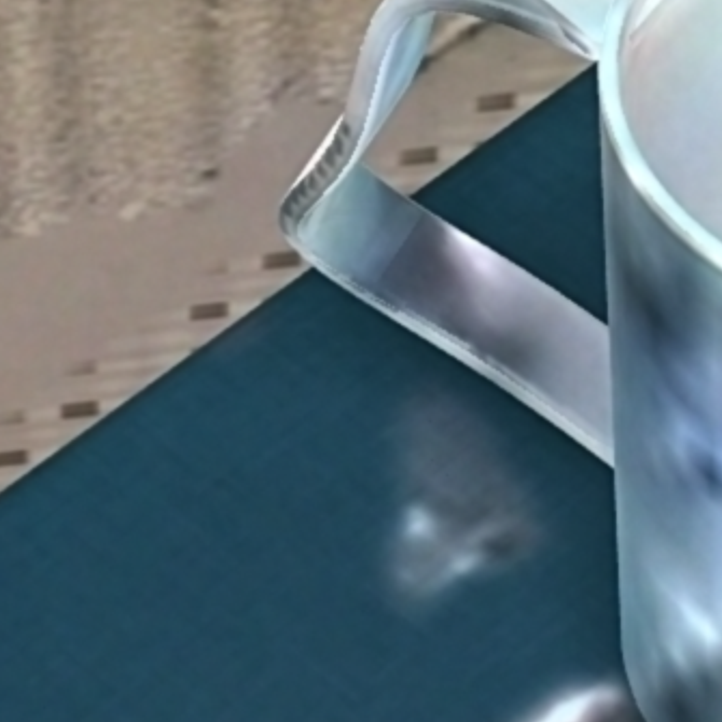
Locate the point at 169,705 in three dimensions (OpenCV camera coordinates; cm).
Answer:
(-2.5, 4.5, 63.0)

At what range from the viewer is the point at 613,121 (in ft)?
1.805

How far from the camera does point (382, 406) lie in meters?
0.665

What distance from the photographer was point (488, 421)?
663 millimetres

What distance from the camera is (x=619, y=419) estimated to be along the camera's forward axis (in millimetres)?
588

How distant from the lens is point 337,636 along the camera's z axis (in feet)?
2.093

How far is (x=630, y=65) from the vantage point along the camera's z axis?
1.867ft

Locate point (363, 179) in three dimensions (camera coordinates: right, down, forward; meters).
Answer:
(0.000, -0.023, 0.625)

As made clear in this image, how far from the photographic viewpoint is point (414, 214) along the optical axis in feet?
2.078

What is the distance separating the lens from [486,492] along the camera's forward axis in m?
0.655

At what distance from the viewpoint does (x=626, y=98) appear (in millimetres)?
569
